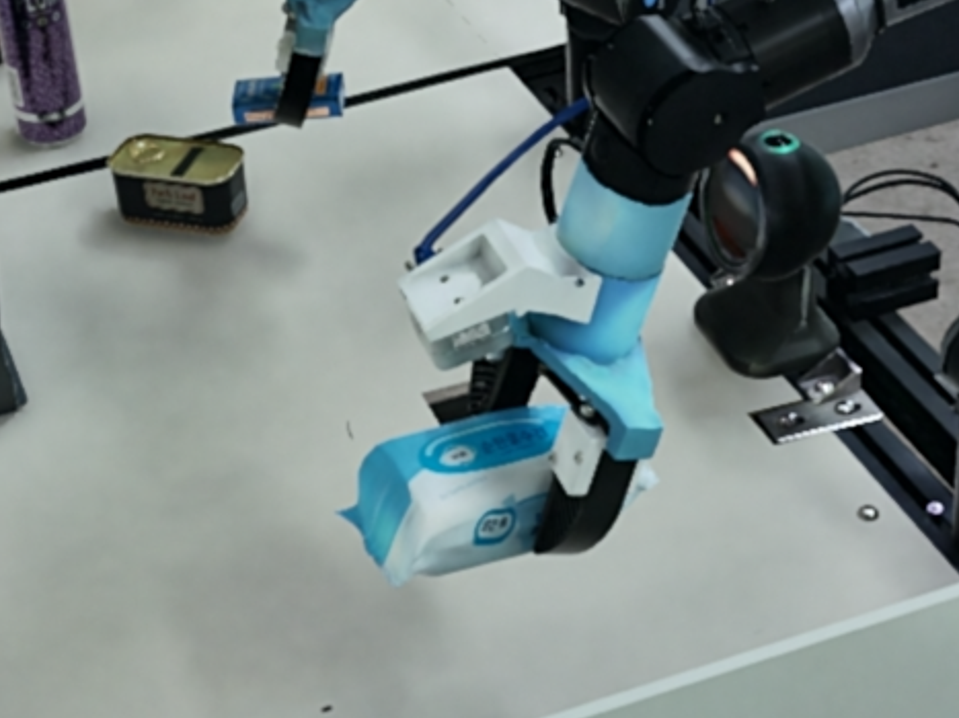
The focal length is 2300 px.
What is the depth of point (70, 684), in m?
1.322
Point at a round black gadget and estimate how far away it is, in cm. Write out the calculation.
Location: (777, 181)
Edge pixels: (764, 379), (771, 129)
Apparent span = √((771 - 764)² + (379 - 129)²) = 250 px
Actual span ≈ 16.5 cm
Distance = focal length · actual span / apparent span = 2300 · 16.5 / 250 = 151.8 cm
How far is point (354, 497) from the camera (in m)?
1.443
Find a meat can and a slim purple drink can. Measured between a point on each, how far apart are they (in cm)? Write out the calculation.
Meat can: at (212, 189), depth ≈ 167.8 cm
Slim purple drink can: at (58, 109), depth ≈ 181.4 cm
Gap in the image plane ≈ 15.2 cm
Depth gap = 181.4 - 167.8 = 13.6 cm
Straight-line distance = √(gap in the image plane² + depth gap²) = √(15.2² + 13.6²) = 20.4 cm
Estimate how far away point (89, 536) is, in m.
1.430
